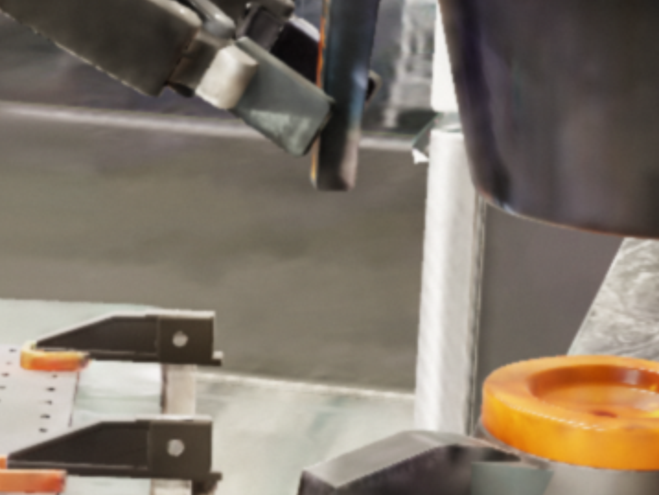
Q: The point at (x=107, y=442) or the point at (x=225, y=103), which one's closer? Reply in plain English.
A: Out of the point at (x=225, y=103) and the point at (x=107, y=442), closest to the camera is the point at (x=225, y=103).
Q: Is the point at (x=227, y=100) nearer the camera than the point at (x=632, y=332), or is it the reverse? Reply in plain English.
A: Depth-wise, of the point at (x=227, y=100) and the point at (x=632, y=332), the nearer is the point at (x=227, y=100).
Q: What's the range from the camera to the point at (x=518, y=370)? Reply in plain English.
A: The scene depth at the point at (x=518, y=370) is 0.968 m.
